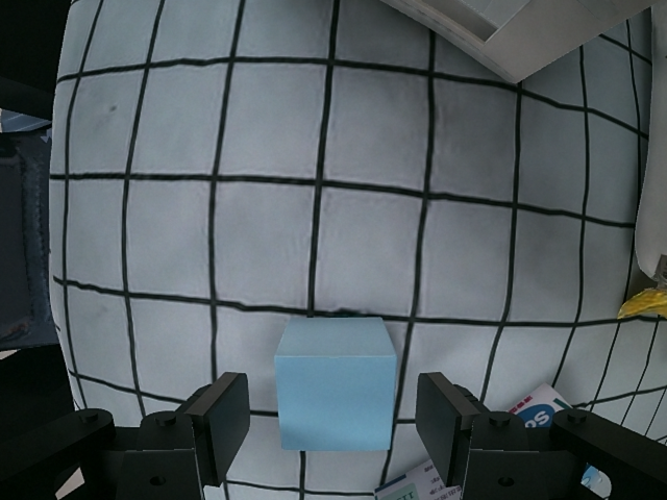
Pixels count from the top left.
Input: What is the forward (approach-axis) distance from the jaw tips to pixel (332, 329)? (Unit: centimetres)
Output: 0.8 cm ahead.
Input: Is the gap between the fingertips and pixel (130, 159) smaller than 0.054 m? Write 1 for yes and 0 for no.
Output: 0
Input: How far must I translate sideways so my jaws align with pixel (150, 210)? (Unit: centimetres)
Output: Just about 7.0 cm to the left.
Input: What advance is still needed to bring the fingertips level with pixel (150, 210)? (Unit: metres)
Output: 0.012 m from the fingertips.
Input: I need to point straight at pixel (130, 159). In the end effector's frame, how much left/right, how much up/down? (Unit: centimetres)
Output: You'd move 8.0 cm to the left and 8.7 cm up.
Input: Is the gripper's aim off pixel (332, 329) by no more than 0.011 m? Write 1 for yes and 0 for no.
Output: 0
